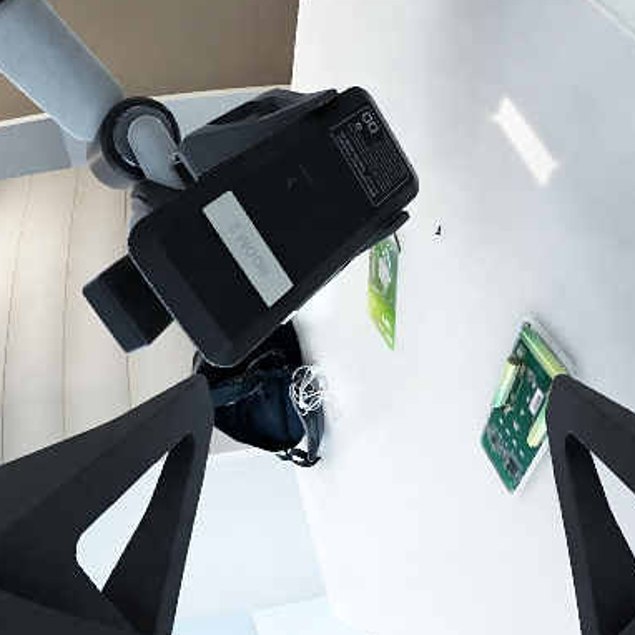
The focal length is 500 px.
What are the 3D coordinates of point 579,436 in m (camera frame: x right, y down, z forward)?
(0.054, 0.026, 0.092)

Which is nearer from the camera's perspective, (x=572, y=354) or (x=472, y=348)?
(x=572, y=354)

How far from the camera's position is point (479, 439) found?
346 millimetres

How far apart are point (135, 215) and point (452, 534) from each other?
1.275 ft

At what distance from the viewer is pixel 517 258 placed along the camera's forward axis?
270 millimetres

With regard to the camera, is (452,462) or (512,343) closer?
(512,343)

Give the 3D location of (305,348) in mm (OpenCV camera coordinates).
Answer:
(-27, 67, 1084)

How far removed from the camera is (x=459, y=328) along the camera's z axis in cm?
35.9

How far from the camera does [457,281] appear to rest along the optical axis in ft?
1.147

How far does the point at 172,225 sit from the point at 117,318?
9.4cm

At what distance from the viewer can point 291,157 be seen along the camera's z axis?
17.7cm

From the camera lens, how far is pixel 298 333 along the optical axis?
1143 millimetres

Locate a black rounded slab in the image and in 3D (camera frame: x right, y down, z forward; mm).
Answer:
(190,250), at (-41, -21, 156)

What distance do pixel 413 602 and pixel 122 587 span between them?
2.051 ft

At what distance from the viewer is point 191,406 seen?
0.109 meters

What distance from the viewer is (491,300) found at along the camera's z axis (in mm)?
308

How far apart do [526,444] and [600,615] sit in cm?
22.3

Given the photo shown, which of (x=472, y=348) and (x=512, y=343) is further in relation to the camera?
(x=472, y=348)
